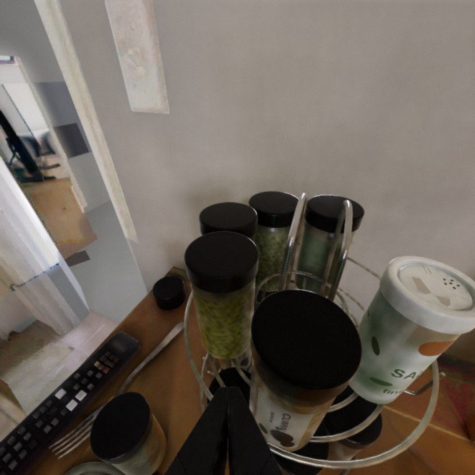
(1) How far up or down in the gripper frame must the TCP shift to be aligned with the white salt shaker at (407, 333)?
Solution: up 0.8 inches
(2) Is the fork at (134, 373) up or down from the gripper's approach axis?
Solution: down
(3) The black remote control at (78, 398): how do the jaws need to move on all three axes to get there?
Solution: left 6.9 inches, down 5.1 inches, forward 5.7 inches
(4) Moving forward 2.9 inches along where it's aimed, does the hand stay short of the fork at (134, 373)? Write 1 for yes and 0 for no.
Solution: 1
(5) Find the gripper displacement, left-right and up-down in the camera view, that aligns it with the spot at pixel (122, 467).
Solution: left 3.6 inches, down 5.1 inches
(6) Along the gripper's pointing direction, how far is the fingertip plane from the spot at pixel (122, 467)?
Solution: 3.0 inches
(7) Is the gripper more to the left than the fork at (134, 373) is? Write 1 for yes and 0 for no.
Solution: 0
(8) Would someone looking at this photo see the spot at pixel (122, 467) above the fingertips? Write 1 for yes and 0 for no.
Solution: 0
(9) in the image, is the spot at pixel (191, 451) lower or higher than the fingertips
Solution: lower
